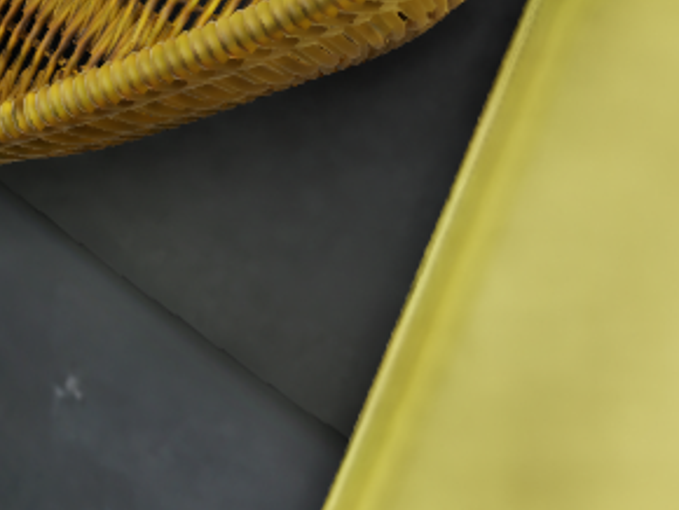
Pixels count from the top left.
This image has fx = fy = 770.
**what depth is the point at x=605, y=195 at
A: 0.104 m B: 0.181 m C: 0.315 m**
B

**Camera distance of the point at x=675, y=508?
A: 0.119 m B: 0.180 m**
B

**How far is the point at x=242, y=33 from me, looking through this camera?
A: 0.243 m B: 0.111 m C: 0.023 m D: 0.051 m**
B

